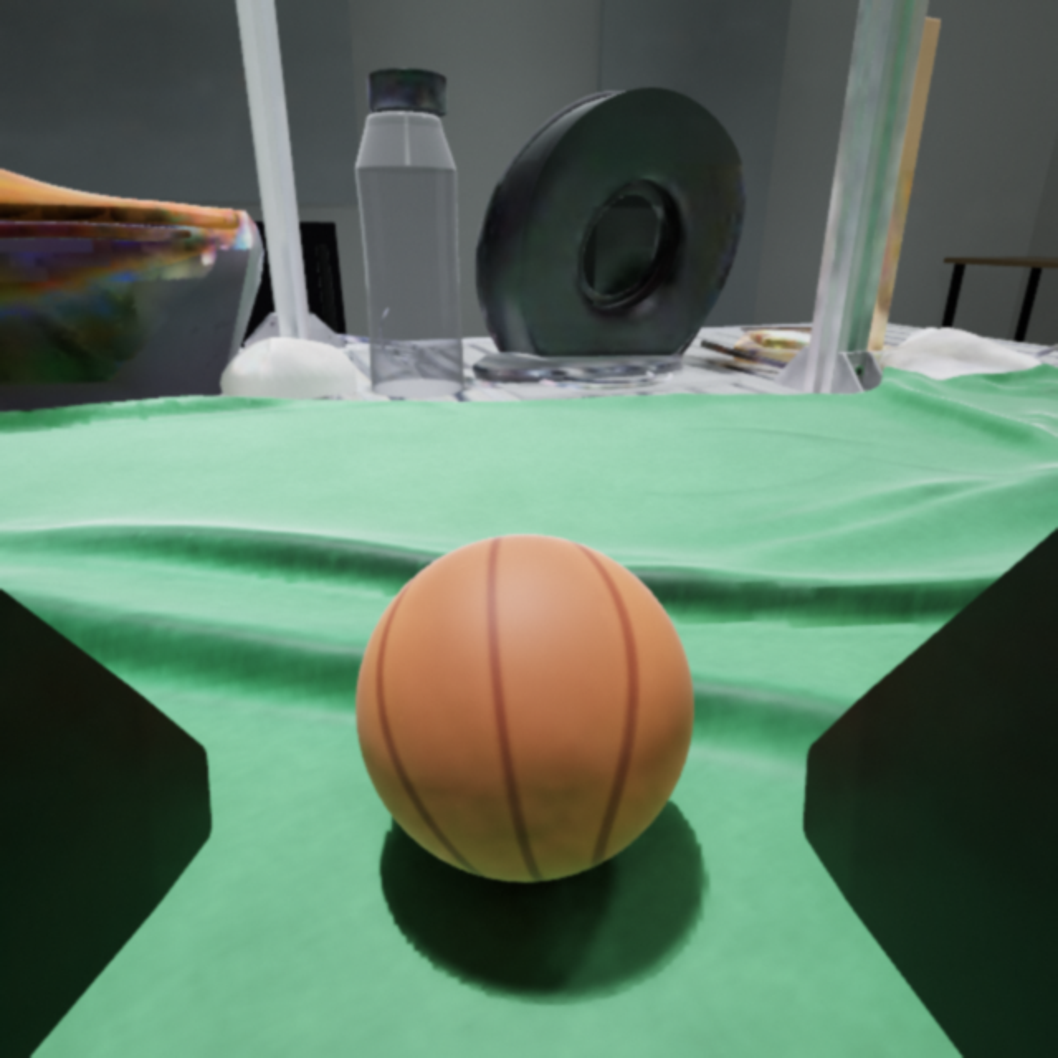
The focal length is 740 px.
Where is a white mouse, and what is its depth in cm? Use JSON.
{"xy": [247, 376], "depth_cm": 50.4}
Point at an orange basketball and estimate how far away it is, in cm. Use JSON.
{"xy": [538, 673], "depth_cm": 10.6}
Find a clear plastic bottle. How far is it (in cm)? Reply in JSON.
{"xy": [397, 210], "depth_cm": 50.1}
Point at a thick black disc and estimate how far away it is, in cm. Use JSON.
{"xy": [605, 240], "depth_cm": 66.2}
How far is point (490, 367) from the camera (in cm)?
57.5
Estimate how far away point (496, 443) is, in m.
0.41
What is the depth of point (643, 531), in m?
0.28
